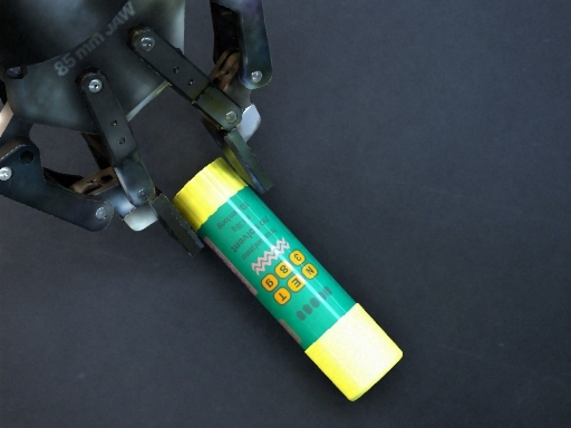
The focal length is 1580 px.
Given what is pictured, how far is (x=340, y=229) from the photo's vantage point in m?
0.69

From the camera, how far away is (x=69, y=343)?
2.214ft

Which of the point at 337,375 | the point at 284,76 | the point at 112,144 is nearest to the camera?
the point at 112,144

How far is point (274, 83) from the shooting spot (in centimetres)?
69.6

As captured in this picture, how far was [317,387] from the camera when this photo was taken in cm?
67.8

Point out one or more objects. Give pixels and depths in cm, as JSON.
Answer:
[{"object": "glue stick", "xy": [243, 214], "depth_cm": 65.7}]

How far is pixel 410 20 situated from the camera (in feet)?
2.31

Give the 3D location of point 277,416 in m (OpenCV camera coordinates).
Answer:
(-0.004, 0.087, 0.675)

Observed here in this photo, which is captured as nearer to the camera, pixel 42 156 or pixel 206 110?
pixel 206 110

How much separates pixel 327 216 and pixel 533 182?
0.09 m

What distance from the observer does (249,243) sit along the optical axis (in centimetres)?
65.5

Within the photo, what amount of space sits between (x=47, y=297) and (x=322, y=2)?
0.584 ft

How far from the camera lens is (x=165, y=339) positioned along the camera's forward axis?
677 mm

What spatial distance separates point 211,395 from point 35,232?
104mm

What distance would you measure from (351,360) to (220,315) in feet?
0.21

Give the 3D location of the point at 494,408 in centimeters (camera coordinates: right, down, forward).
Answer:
(9.0, 8.4, 68.1)

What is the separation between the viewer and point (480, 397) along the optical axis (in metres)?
0.68
